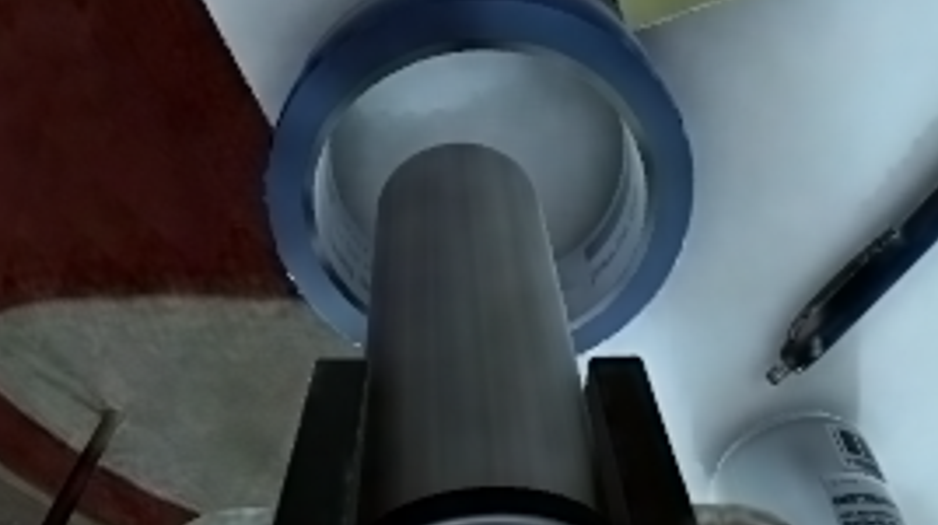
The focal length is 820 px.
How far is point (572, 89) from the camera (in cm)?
18.8
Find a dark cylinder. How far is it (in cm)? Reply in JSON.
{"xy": [502, 393], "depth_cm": 9.3}
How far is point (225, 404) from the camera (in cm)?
78.6
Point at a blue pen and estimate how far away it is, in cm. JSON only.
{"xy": [810, 341], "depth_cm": 21.5}
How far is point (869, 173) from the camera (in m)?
0.198
